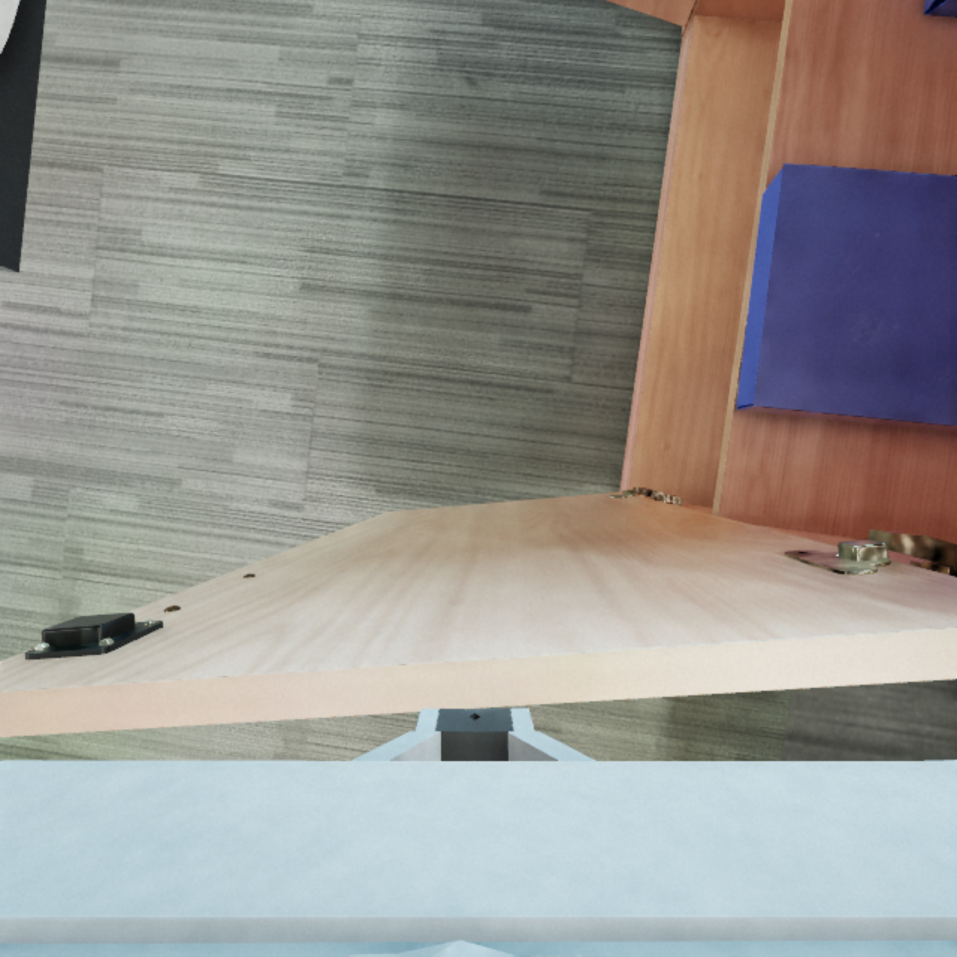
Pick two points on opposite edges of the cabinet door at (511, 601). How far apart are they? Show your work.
Physical size ≈ 43.0 cm
Endpoints: (42, 630), (949, 574)
Apparent size = √((949 − 42)² + (630 − 574)²) = 909 px
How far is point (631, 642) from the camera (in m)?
0.20
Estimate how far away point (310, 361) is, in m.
1.08
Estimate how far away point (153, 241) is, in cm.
109.3
